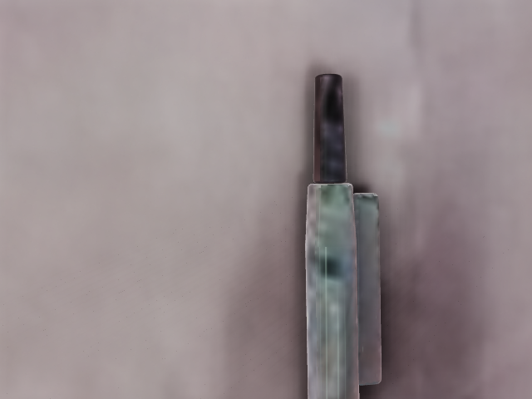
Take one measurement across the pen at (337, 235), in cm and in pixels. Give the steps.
Actual size: about 1.5 cm
Endpoints: (305, 236), (379, 235)
Apparent size = sqrt((379 - 305)^2 + (236 - 235)^2) = 74 px
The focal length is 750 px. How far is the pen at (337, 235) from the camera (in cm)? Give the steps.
Distance from the camera = focal length * actual size / apparent size = 750 * 1.5 / 74 = 15.2 cm
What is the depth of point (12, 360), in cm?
15.4
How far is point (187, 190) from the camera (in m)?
0.152
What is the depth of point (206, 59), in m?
0.151
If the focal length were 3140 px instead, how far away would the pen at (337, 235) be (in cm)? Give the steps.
Distance from the camera = focal length * actual size / apparent size = 3140 * 1.5 / 74 = 63.6 cm
